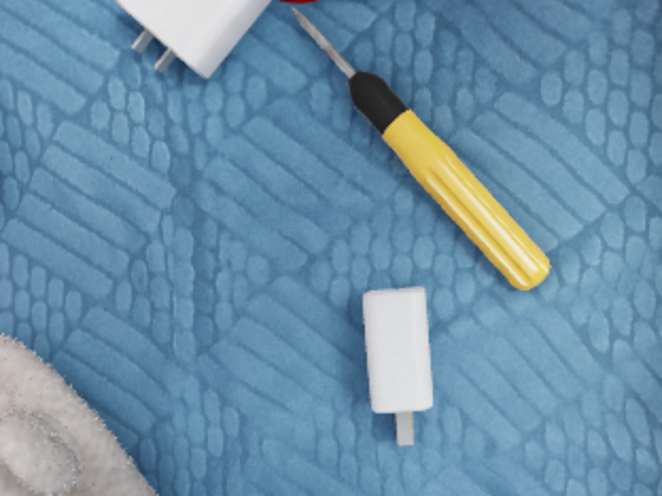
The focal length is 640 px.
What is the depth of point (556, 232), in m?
0.27
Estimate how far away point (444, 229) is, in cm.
27.2
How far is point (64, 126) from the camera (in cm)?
28.2
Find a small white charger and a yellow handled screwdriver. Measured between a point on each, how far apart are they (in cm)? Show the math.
Small white charger: at (391, 314), depth ≈ 24.1 cm
Yellow handled screwdriver: at (429, 151), depth ≈ 25.5 cm
Difference across the image ≈ 6.7 cm
Depth difference = 25.5 - 24.1 = 1.4 cm
Distance = sqrt(difference across the image^2 + depth difference^2) = sqrt(6.7^2 + 1.4^2) = 6.8 cm
